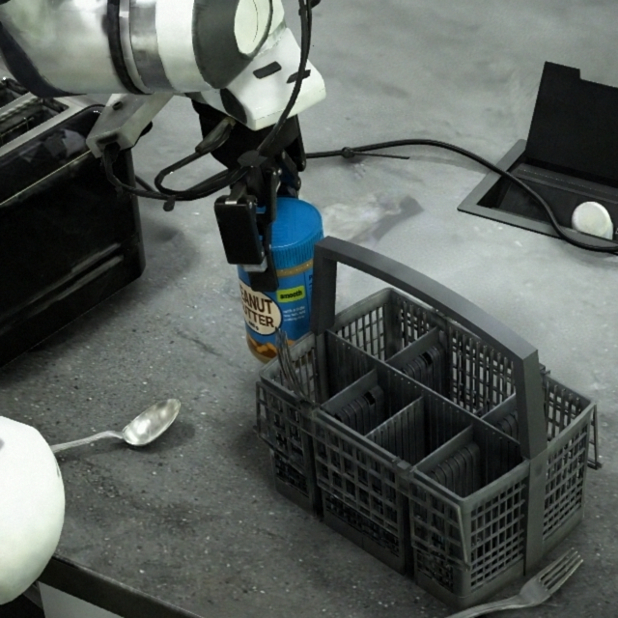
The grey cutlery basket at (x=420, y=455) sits 5 feet from the camera.
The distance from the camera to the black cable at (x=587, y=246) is 6 feet.
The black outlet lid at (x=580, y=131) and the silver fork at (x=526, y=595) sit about 2 feet from each other.
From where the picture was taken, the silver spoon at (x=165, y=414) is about 5 feet away.
